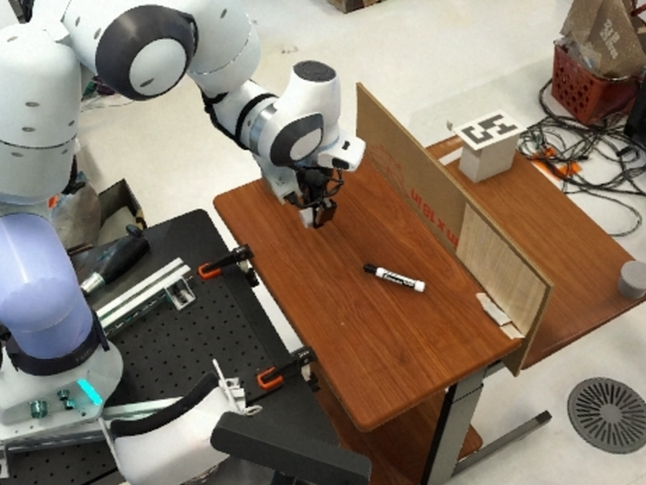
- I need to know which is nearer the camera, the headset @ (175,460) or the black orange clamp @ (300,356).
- The headset.
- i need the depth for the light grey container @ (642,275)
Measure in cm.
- Around 146 cm.
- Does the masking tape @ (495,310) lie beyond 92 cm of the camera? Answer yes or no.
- Yes.
